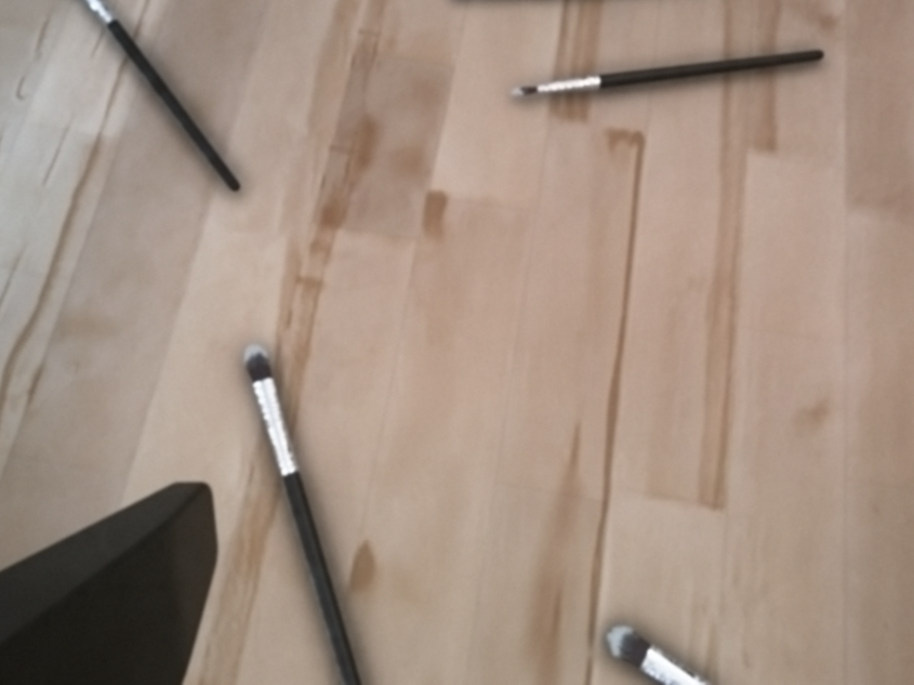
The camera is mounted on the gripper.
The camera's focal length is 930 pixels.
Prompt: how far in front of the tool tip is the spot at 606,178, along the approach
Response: Approx. 30.0cm

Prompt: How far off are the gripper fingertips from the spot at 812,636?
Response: Approx. 26.8cm

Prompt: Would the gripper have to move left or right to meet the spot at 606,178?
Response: Right

